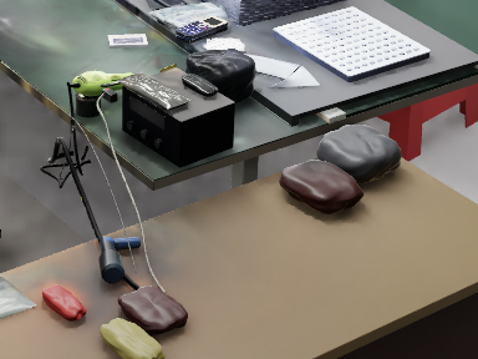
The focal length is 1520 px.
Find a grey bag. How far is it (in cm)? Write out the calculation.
Pixel: (374, 147)
Opposite edges: (328, 133), (392, 171)
Apparent span = √((392 − 328)² + (171 − 133)²) = 74 px
Real span ≈ 15.2 cm
Depth = focal length × real span / apparent span = 1520 × 15.2 / 74 = 312.2 cm
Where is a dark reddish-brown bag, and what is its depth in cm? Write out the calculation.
Pixel: (321, 191)
Opposite edges: (287, 167), (355, 204)
Apparent span = √((355 − 287)² + (204 − 167)²) = 77 px
Real span ≈ 16.1 cm
Depth = focal length × real span / apparent span = 1520 × 16.1 / 77 = 317.8 cm
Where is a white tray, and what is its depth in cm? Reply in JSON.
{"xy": [291, 38], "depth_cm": 339.2}
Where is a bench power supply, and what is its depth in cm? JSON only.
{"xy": [182, 127], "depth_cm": 291.3}
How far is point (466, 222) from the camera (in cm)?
299.4
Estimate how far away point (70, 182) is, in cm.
441.6
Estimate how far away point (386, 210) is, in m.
3.014
